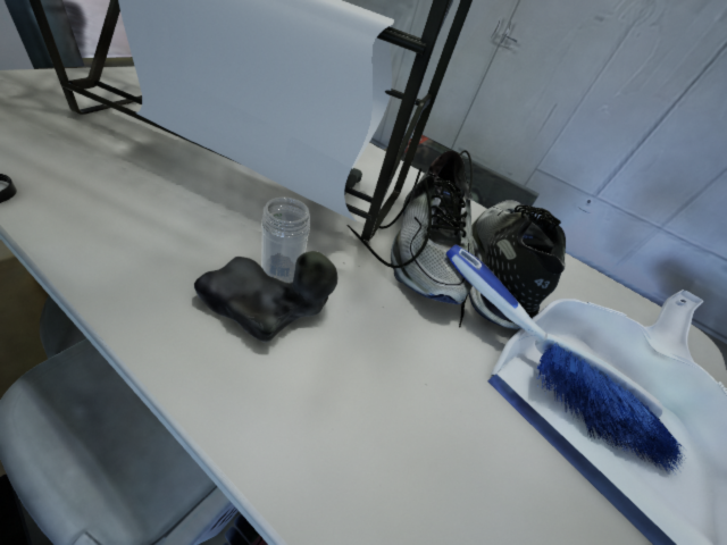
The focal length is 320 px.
what's the real distance the running shoes at (446,182) to the blue hand brush at (573,371)
Reply in plain English.

From the running shoes at (446,182) to the blue hand brush at (573,371) it is 275 mm.

What's the 3D distance the black wire rack at (395,143) to the spot at pixel (13,92)? Reply in plain English.

As the crow flies, the black wire rack at (395,143) to the spot at pixel (13,92) is 645 mm.

In this picture, how far from the camera is the black wire rack at (395,143)? Reply in plain English.

Measured from the camera, the black wire rack at (395,143) is 359 mm away.

Say whether the blue hand brush at (573,371) sits closer to the lens than the running shoes at (446,182) does.

yep

depth of the spot at pixel (241,291)
Reply in plain English.

From the lens, the spot at pixel (241,291) is about 317 mm away.

If I drew a straight line from the spot at pixel (241,291) to the spot at pixel (412,387), how long would it be? Reply in plain English.

The distance from the spot at pixel (241,291) to the spot at pixel (412,387) is 200 mm.

